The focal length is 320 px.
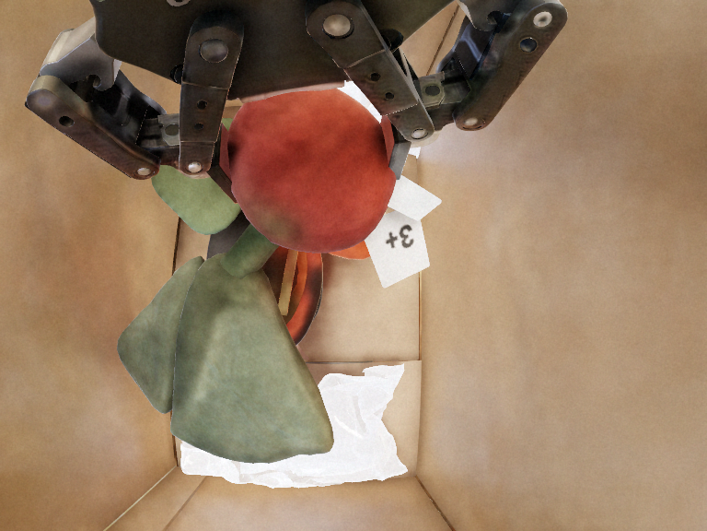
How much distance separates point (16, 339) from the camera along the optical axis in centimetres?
7.2

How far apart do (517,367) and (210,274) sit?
13.8cm

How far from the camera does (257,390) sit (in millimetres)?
129

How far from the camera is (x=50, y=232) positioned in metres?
0.095

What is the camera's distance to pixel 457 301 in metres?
0.178

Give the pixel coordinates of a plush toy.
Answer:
(308, 184)

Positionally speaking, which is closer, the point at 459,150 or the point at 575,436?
the point at 575,436

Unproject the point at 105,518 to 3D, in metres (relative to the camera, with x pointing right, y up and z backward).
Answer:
(-0.139, -0.142, -0.098)

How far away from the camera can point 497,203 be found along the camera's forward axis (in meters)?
0.135

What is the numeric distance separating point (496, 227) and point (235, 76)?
12.2 centimetres

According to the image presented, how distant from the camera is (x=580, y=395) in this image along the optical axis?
0.074 metres

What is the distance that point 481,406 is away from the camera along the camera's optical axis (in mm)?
135

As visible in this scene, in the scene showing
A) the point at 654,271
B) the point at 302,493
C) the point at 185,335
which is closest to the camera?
the point at 654,271

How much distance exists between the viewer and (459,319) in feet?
0.565

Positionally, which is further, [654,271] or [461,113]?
[461,113]

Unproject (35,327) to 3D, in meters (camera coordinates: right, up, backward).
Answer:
(-0.135, -0.026, -0.084)

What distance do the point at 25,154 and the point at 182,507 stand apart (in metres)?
0.215

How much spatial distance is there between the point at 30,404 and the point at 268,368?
0.374 feet
